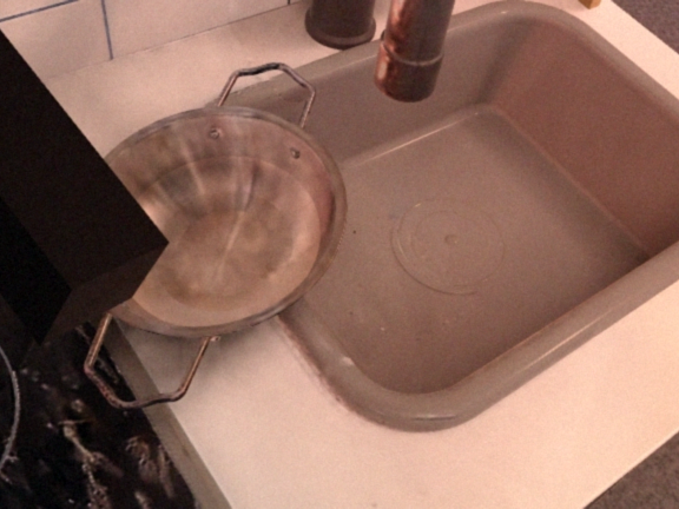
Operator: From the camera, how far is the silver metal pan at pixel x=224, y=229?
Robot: approx. 309 mm
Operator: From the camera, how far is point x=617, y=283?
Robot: approx. 317 mm
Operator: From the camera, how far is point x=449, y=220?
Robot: approx. 418 mm
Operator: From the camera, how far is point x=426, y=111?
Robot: approx. 442 mm
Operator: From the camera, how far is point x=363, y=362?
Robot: approx. 361 mm
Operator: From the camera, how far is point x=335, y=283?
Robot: approx. 386 mm
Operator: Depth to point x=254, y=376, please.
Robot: approx. 280 mm
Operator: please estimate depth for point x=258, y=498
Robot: approx. 254 mm
